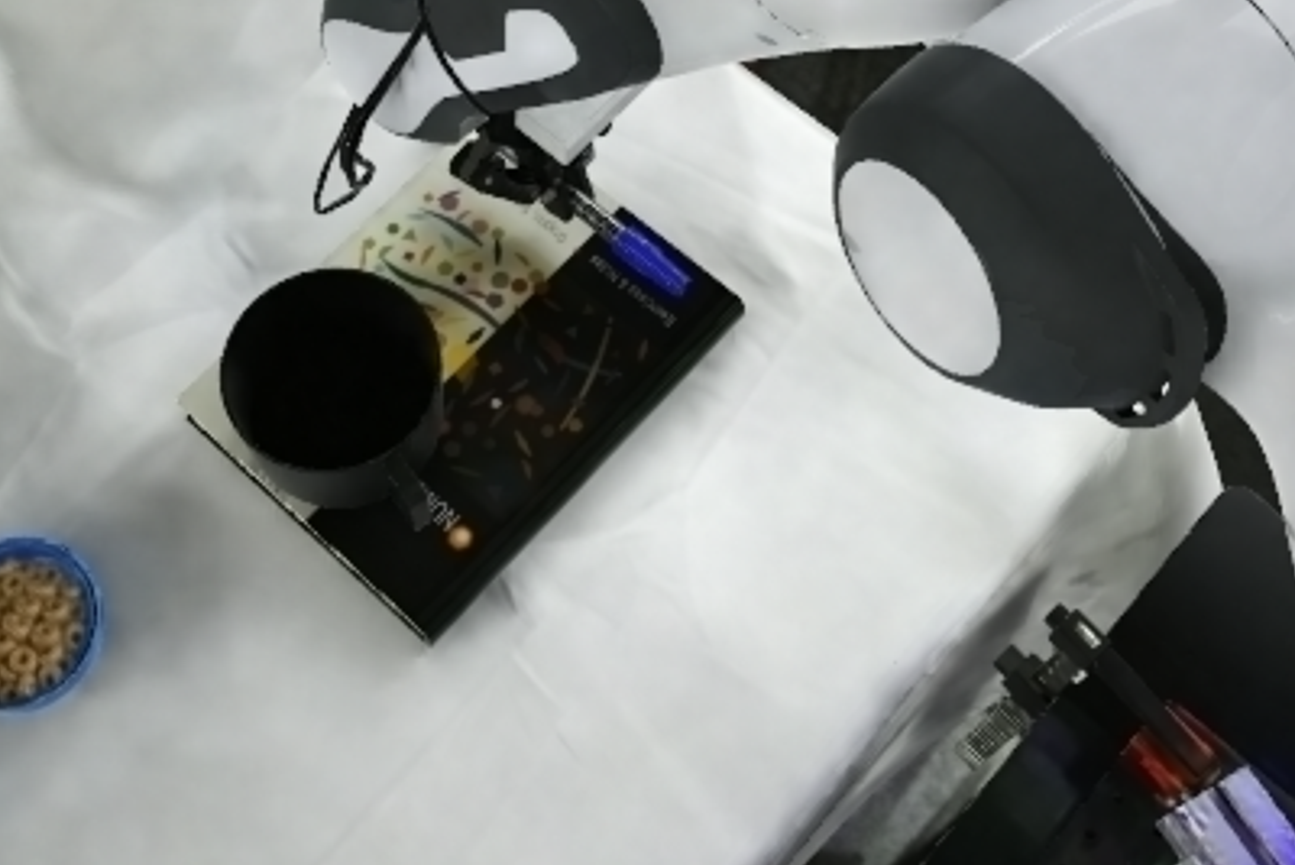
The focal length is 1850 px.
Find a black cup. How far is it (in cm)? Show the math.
Location: (364, 396)
Endpoints: (316, 504), (347, 269)
Span in pixels = √((347 - 316)² + (504 - 269)²) = 237 px
Physical span ≈ 13.6 cm
Depth = focal length · physical span / span in pixels = 1850 · 13.6 / 237 = 106.2 cm
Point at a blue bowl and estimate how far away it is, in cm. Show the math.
Location: (50, 623)
Endpoints: (14, 537), (14, 715)
Span in pixels = 715 - 537 = 178 px
Physical span ≈ 10.5 cm
Depth = focal length · physical span / span in pixels = 1850 · 10.5 / 178 = 109.1 cm
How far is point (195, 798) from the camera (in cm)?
103.3
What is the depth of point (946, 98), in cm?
49.4
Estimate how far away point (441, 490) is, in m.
1.09
